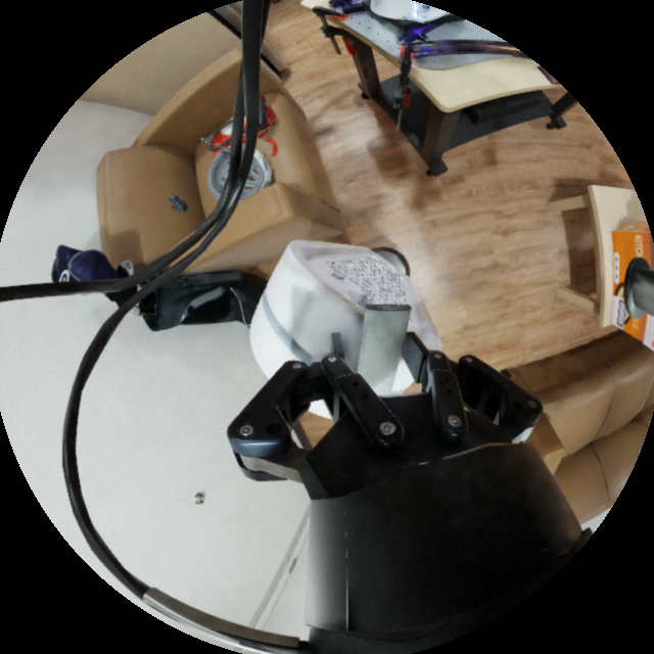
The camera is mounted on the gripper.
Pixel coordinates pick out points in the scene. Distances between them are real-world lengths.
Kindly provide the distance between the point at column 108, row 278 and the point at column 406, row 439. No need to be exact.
approximately 76 cm

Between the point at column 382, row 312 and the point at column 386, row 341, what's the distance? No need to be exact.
approximately 2 cm

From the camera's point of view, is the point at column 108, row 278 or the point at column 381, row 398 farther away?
the point at column 108, row 278

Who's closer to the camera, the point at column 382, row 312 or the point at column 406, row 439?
the point at column 406, row 439

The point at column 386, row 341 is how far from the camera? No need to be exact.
approximately 15 cm

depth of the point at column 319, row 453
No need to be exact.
approximately 7 cm

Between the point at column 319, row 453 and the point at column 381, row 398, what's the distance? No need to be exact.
approximately 4 cm

